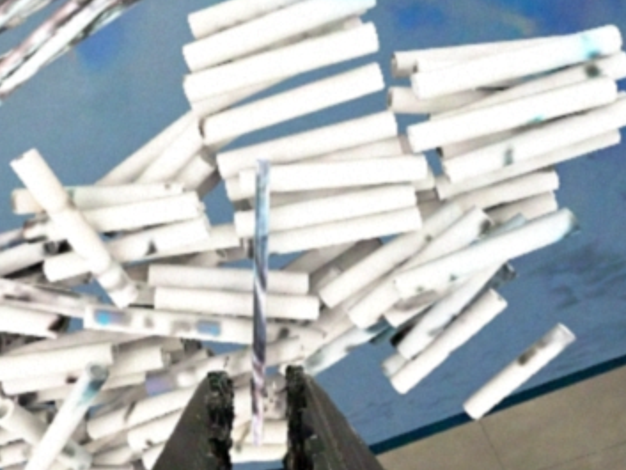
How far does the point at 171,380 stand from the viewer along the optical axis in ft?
0.447

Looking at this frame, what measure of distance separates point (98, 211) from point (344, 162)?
58 millimetres

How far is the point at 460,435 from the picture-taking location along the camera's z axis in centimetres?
138.0

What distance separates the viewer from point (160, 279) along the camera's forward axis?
0.437 feet

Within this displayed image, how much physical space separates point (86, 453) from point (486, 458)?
144.3 cm

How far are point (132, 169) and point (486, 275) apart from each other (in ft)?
0.324

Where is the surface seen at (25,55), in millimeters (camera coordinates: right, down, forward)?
(-65, -41, 109)

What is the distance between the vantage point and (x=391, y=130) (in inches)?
4.75

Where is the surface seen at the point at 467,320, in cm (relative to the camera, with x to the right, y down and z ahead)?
(4.3, 2.3, 16.2)

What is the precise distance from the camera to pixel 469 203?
0.459ft

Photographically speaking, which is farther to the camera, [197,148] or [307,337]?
[307,337]

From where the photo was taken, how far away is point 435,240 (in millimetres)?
133

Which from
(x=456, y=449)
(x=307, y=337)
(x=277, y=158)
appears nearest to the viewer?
(x=277, y=158)

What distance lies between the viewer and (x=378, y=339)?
0.550ft

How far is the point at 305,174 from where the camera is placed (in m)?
0.118

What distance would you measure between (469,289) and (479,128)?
0.054 metres

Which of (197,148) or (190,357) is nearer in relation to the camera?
(197,148)

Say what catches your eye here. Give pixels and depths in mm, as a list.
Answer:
- metal rod (261,187): 114 mm
